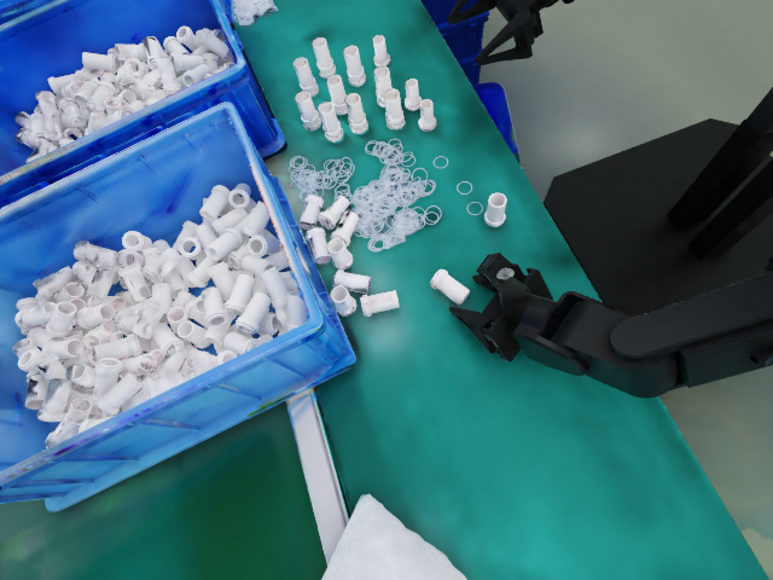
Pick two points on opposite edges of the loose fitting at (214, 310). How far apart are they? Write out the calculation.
True span ≈ 5.5 cm
Edges: (210, 287), (218, 327)
Apparent span = √((218 − 210)² + (327 − 287)²) = 41 px
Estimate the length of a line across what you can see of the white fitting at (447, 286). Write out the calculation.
True span ≈ 5.6 cm
Edges: (434, 275), (464, 300)
Apparent span = √((464 − 434)² + (300 − 275)²) = 39 px
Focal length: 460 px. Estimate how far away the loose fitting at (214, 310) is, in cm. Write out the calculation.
Depth = focal length × true span / apparent span = 460 × 5.5 / 41 = 61.7 cm
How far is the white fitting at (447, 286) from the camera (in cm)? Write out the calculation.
Depth = focal length × true span / apparent span = 460 × 5.6 / 39 = 66.1 cm
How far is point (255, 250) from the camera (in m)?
0.640
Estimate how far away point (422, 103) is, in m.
0.730
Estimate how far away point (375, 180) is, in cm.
72.7
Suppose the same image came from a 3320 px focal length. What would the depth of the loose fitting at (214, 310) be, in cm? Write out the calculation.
Depth = focal length × true span / apparent span = 3320 × 5.5 / 41 = 445.4 cm
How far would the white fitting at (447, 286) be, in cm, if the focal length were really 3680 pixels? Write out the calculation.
Depth = focal length × true span / apparent span = 3680 × 5.6 / 39 = 528.4 cm
